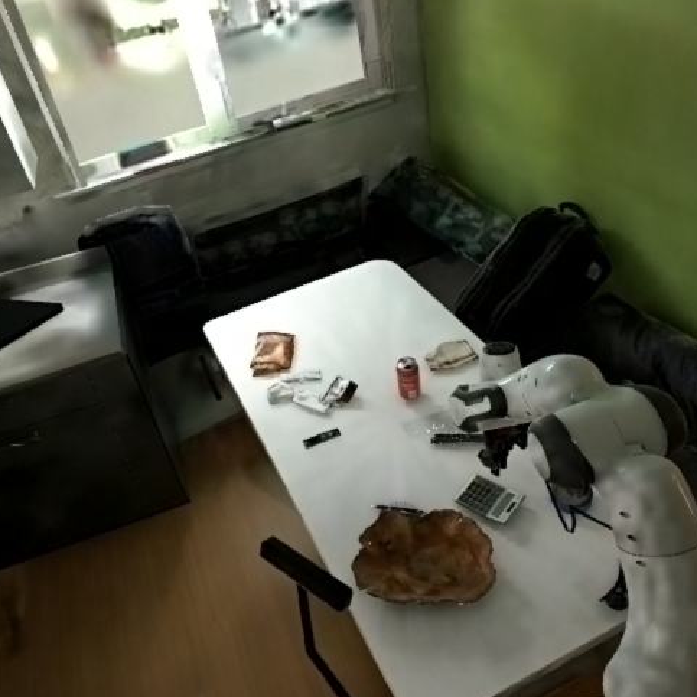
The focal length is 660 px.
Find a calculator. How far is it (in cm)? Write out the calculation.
Pixel: (476, 500)
Opposite edges: (464, 486), (515, 511)
Apparent size = √((515 - 464)² + (511 - 486)²) = 57 px
True size ≈ 13.8 cm
Distance = focal length · true size / apparent size = 660 · 13.8 / 57 = 159.8 cm
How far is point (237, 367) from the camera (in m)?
2.192
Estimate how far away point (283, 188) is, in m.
3.105
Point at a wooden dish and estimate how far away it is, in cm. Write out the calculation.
Pixel: (426, 556)
Opposite edges: (355, 557), (490, 557)
Apparent size = 490 - 355 = 135 px
True size ≈ 29.7 cm
Distance = focal length · true size / apparent size = 660 · 29.7 / 135 = 145.2 cm
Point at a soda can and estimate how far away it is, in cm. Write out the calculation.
Pixel: (410, 391)
Opposite edges: (406, 356), (410, 399)
Apparent size = √((410 - 406)² + (399 - 356)²) = 43 px
True size ≈ 13.1 cm
Distance = focal length · true size / apparent size = 660 · 13.1 / 43 = 201.1 cm
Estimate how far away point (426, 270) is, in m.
2.844
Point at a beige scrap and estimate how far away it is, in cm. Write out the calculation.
Pixel: (445, 354)
Opposite edges: (427, 363), (470, 346)
Apparent size = √((470 - 427)² + (363 - 346)²) = 46 px
True size ≈ 14.8 cm
Distance = focal length · true size / apparent size = 660 · 14.8 / 46 = 212.3 cm
